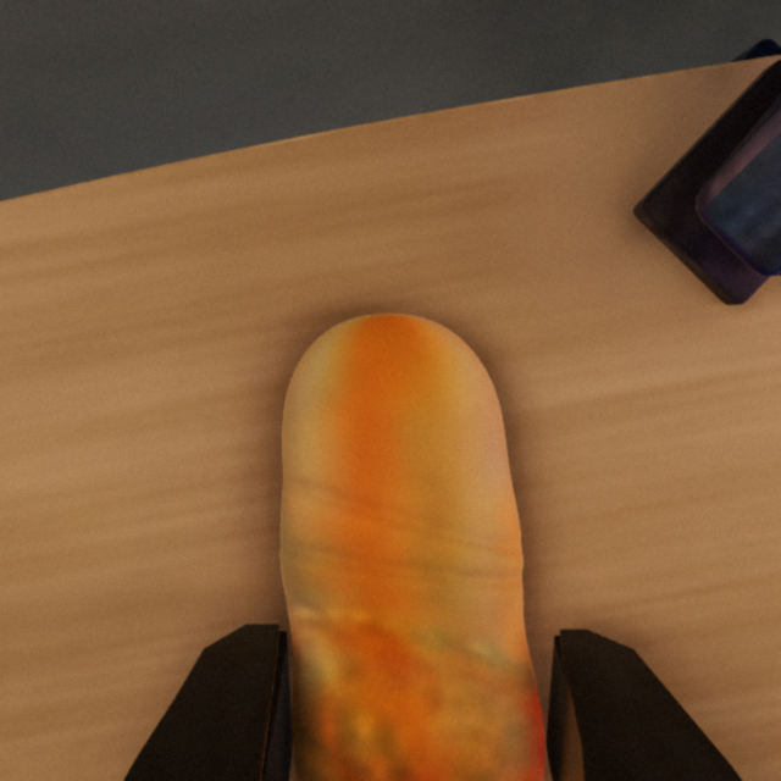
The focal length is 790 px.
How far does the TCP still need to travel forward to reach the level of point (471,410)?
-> 7 mm.
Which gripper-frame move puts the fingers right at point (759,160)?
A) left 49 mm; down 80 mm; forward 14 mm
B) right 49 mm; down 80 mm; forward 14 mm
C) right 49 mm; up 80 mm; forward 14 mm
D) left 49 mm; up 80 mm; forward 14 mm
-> C
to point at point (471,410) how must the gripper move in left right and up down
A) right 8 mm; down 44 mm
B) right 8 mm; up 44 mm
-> B
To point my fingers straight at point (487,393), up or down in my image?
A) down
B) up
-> B
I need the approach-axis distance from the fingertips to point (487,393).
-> 10 mm.
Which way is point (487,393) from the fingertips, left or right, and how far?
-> Right 10 mm.
